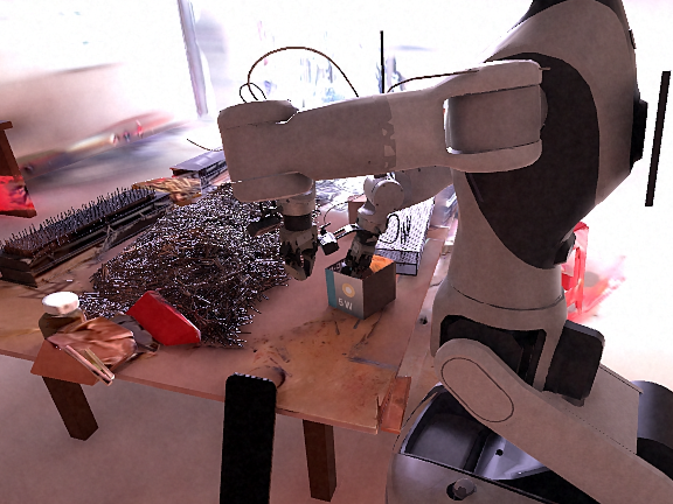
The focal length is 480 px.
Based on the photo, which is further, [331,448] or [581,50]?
[331,448]

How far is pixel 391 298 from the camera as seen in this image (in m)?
1.277

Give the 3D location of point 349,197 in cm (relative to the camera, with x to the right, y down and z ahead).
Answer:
(5.4, -18.5, 169.9)

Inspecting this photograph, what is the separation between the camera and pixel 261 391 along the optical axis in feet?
3.078

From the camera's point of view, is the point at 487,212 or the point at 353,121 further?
the point at 487,212

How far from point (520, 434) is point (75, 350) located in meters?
0.947

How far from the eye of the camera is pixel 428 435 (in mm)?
1221

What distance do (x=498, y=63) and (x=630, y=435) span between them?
706 mm

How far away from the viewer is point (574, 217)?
2.408 feet

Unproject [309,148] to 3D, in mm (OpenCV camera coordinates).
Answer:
(-29, -116, 563)

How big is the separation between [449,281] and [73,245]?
3.860 feet

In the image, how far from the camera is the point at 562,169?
2.234ft

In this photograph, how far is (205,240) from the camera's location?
1.330 m

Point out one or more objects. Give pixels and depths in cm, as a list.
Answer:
- red box (154, 322): 118.6 cm
- cardboard box (373, 280): 119.0 cm

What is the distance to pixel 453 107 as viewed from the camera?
58.6cm

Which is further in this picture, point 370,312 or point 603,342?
point 370,312

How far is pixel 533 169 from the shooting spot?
689mm

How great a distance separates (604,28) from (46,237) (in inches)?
58.15
